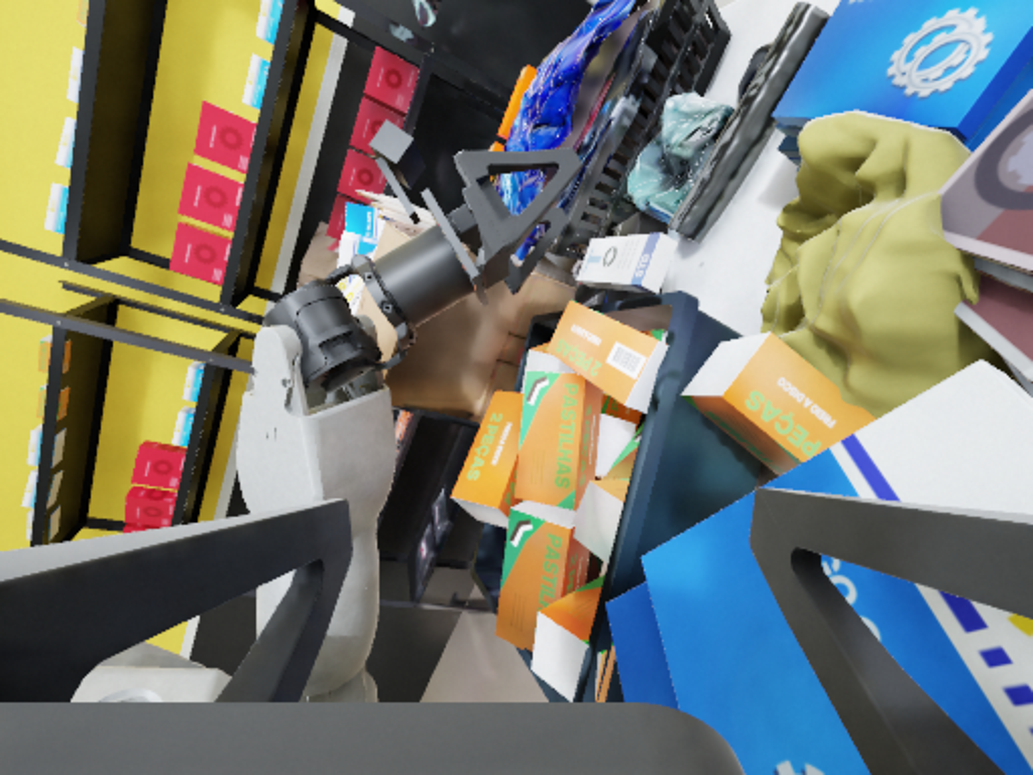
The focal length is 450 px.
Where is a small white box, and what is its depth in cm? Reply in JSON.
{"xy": [638, 267], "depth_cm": 42.6}
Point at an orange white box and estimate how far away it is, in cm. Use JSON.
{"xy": [559, 665], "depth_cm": 29.2}
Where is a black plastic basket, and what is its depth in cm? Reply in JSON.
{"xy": [717, 49], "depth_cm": 50.3}
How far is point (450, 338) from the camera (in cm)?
54.8
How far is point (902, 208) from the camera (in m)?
0.194
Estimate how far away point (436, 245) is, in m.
0.319
